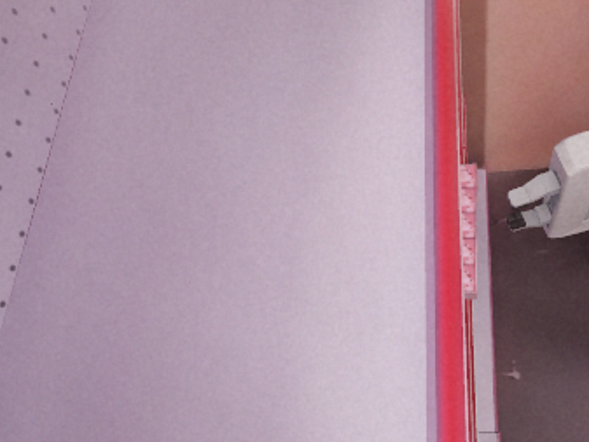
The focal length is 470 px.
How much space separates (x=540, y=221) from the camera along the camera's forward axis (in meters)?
0.50

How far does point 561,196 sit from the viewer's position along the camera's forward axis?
426mm

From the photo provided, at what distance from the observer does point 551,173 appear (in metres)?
0.43

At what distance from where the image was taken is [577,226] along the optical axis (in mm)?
517

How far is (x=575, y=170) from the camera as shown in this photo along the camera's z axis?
37.9cm
